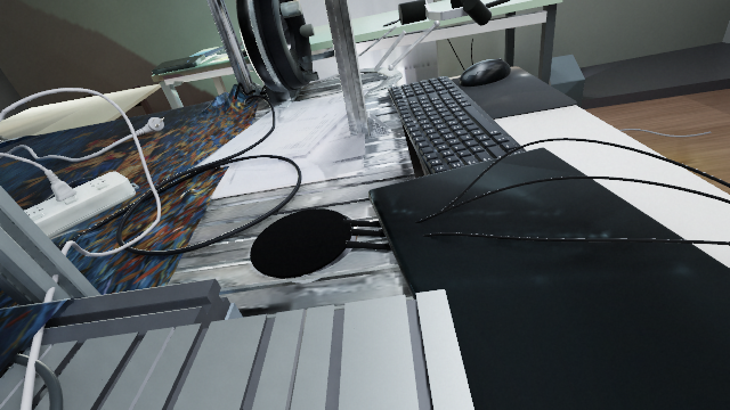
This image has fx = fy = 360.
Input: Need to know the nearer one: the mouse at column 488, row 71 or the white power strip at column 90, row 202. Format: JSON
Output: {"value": "white power strip"}
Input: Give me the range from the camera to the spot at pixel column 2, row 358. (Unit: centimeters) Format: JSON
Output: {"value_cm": 20.9}
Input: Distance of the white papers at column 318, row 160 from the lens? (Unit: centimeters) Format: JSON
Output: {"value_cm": 53.1}
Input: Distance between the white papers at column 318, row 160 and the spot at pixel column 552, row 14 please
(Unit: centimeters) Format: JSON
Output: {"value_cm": 147.2}
